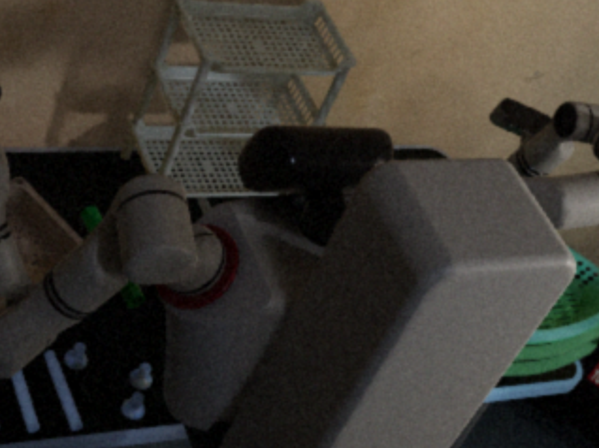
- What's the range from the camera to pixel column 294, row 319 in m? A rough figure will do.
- 1.4 m
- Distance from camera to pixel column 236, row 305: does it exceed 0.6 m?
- Yes
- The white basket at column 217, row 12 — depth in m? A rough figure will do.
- 2.1 m
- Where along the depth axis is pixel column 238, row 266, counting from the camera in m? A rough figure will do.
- 1.5 m
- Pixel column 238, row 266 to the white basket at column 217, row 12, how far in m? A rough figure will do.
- 0.8 m
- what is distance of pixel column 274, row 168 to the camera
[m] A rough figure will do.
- 1.5 m
